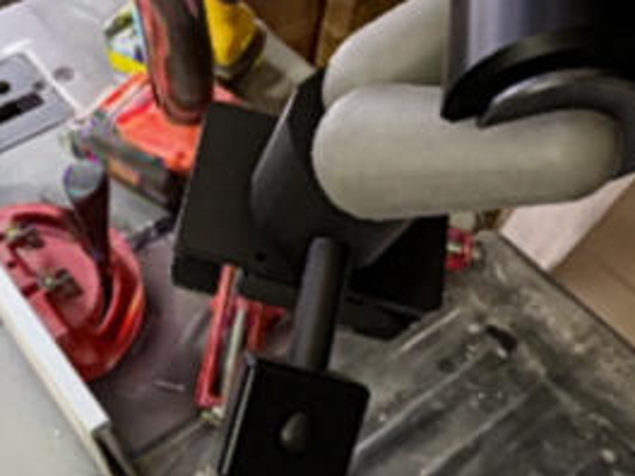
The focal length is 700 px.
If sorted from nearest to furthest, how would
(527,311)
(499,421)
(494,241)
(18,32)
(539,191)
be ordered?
(539,191) < (499,421) < (527,311) < (494,241) < (18,32)

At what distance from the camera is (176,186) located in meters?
0.456

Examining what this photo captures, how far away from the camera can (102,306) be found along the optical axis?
0.424 meters

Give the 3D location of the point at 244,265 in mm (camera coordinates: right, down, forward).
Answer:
(-27, 10, 250)

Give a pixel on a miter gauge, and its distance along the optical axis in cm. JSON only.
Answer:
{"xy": [27, 253], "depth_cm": 42.5}

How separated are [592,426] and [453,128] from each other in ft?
1.024

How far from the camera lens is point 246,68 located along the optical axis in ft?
1.821

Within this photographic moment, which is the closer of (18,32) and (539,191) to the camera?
(539,191)

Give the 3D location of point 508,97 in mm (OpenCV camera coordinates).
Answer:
(42, -31, 171)

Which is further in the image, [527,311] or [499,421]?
[527,311]

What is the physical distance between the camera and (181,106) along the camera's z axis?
1.450 ft

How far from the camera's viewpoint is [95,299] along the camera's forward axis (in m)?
0.412

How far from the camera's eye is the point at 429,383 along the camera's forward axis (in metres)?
0.433

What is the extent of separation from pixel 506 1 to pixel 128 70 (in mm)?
437

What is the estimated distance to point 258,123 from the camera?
27.7cm

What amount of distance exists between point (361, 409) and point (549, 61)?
4.43 inches

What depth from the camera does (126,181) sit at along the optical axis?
47.5 cm

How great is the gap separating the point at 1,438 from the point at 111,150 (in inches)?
7.91
